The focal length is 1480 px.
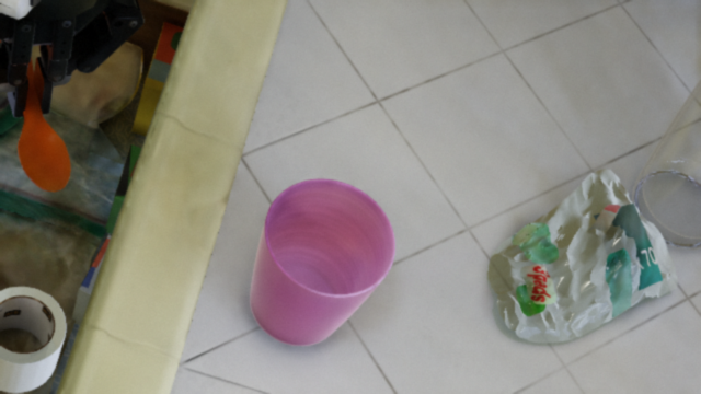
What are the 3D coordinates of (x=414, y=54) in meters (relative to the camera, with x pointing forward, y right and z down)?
(1.015, 0.044, -0.098)

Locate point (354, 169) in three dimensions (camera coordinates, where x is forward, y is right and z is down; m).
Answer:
(0.951, 0.002, -0.018)

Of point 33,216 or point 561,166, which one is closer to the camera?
point 561,166

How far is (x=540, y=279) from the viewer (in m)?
0.924

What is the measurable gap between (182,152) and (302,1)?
0.162 m

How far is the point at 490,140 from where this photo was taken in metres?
0.994

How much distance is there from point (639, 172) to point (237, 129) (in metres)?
0.281

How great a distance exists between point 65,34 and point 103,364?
216 mm

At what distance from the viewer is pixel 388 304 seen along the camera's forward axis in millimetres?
906

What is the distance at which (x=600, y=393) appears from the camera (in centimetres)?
91.4

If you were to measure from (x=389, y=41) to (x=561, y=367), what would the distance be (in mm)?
256

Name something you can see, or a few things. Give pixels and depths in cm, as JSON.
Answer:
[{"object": "tape roll", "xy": [47, 323], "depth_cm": 101.2}, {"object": "orange spoon", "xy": [36, 148], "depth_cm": 96.8}, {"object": "pink plastic cup", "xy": [310, 252], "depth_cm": 89.0}]

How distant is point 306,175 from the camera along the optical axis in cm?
93.9

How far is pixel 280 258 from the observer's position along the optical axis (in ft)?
2.920

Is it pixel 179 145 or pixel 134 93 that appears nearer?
pixel 179 145

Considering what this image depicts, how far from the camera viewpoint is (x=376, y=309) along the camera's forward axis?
902mm

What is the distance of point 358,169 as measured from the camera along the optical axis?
0.952m

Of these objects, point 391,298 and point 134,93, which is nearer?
point 391,298
